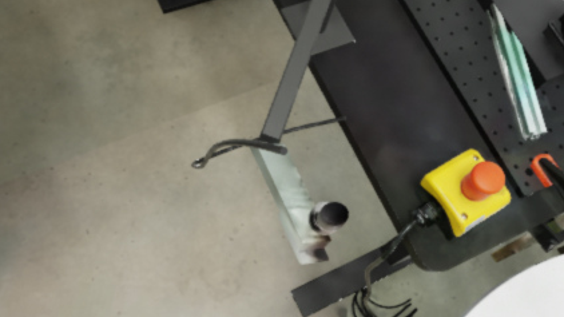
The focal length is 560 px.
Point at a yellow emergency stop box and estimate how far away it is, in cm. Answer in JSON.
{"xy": [437, 205], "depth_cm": 65.3}
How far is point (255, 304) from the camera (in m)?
1.437
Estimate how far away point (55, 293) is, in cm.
136.8
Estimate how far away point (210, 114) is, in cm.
160.6
